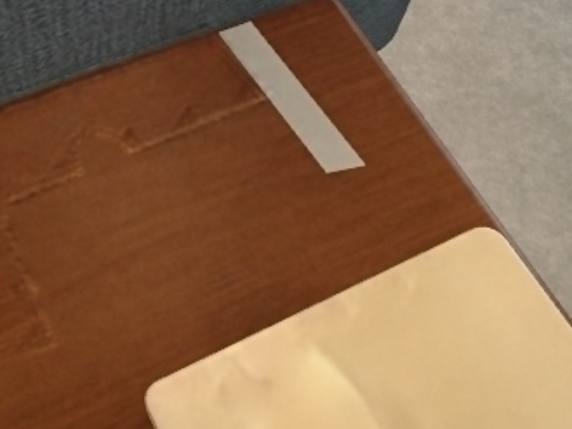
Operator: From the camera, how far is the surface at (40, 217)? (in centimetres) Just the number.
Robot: 35.1
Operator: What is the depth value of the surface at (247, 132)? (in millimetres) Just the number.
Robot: 395
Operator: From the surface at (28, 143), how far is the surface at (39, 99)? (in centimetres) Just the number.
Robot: 3.0
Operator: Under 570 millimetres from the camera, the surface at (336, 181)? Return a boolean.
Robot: true
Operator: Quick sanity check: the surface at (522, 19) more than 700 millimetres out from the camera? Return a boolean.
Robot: true
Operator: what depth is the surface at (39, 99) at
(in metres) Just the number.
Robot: 0.383
